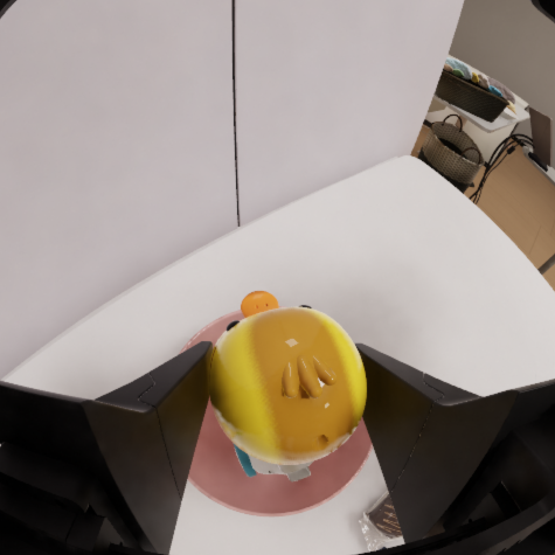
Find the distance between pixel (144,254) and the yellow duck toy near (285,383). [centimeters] 26.3
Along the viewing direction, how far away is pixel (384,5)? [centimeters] 20.5
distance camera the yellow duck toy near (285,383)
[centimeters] 6.4
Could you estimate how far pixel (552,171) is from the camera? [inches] 23.5
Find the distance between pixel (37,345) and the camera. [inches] 9.5
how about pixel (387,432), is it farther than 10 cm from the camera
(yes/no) no
